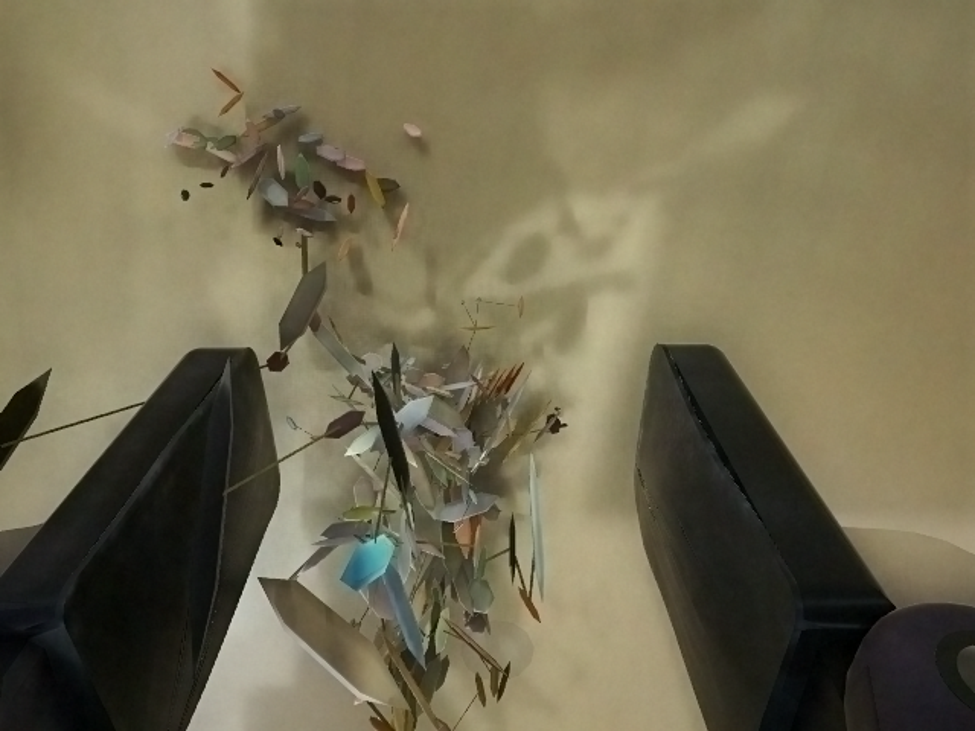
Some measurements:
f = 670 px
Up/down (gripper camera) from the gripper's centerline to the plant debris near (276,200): up
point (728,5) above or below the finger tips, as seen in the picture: above
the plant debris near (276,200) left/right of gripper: left
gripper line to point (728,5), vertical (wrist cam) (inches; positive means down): -1.7
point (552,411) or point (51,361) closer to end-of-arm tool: point (552,411)
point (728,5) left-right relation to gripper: right
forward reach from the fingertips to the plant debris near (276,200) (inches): 0.6
